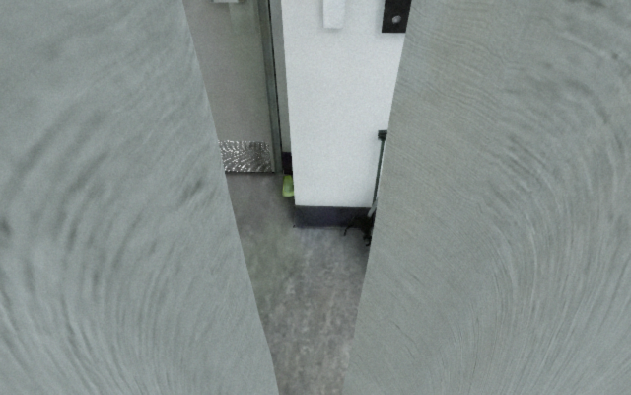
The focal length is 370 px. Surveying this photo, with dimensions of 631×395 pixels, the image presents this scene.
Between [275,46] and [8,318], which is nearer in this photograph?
[8,318]

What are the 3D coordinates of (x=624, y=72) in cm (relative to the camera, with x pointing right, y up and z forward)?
(7.1, 2.9, 8.5)

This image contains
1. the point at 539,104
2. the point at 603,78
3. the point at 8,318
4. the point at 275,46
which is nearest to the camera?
the point at 8,318

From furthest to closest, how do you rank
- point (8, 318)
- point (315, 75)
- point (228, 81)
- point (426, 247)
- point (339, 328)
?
point (228, 81) → point (339, 328) → point (315, 75) → point (426, 247) → point (8, 318)

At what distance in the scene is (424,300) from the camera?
225 mm

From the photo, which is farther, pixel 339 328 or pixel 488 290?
pixel 339 328

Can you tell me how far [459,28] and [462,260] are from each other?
10.4 centimetres

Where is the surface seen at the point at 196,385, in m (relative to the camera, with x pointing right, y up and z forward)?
(-0.028, -0.044, 0.087)

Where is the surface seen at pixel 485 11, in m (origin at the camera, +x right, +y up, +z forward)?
(0.053, 0.058, 0.116)

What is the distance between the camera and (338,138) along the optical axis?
1461mm

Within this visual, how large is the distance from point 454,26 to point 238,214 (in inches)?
72.80

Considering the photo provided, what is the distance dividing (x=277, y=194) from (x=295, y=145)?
565 mm

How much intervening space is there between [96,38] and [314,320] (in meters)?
1.560

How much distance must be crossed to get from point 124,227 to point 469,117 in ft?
0.405

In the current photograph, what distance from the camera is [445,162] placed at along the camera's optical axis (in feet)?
0.524

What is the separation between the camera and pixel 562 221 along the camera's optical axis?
10.4 centimetres

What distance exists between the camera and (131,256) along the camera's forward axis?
0.061 m

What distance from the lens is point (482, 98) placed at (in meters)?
0.131

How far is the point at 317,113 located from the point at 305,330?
0.853 m

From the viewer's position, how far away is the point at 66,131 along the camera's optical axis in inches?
1.84

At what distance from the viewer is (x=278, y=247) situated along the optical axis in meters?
1.772

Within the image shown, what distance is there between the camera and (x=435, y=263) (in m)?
0.200
